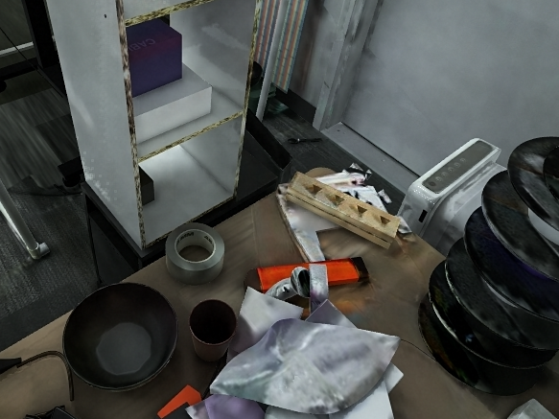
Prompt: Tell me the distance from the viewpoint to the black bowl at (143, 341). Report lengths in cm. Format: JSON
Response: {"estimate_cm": 74.0}

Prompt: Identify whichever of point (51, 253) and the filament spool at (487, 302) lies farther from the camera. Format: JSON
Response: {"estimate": "point (51, 253)"}

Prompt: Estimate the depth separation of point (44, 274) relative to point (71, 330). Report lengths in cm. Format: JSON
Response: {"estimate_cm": 86.9}

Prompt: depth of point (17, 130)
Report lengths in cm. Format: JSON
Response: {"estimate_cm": 199.5}

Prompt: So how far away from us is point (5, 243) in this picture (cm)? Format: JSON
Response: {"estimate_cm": 160.9}

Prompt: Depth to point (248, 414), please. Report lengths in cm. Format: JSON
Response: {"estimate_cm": 65.7}

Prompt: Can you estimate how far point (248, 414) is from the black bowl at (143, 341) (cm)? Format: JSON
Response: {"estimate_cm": 20.8}

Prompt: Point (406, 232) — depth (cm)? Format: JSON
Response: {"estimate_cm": 98.4}

